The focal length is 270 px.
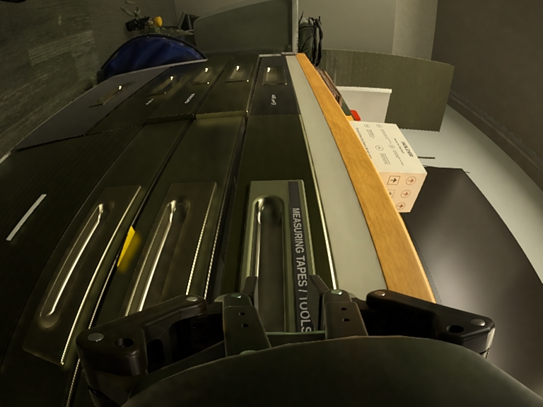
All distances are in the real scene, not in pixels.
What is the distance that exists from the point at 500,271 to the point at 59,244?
1376 mm

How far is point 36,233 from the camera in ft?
0.74

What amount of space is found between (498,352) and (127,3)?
239.6 centimetres

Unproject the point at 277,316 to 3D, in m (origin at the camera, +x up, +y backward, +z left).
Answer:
(-0.079, -0.177, -0.004)

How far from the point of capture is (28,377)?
0.363ft

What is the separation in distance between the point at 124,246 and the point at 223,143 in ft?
0.63

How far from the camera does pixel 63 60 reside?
0.75 meters

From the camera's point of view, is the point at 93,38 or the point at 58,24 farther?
the point at 93,38

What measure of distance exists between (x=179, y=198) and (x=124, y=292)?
10.9 centimetres

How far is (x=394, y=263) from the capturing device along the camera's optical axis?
0.19 m

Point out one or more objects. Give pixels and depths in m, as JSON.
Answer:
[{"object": "closed drawer", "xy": [274, 74], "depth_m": 0.681}]

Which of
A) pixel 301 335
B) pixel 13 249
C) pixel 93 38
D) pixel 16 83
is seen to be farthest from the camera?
pixel 93 38

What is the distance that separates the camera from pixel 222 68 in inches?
26.38

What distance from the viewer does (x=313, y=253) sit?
20.4cm

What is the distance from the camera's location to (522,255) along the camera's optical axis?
877mm

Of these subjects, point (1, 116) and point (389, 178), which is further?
point (1, 116)

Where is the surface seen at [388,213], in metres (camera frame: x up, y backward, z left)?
(-0.009, -0.236, -0.109)

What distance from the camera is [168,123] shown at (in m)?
0.41
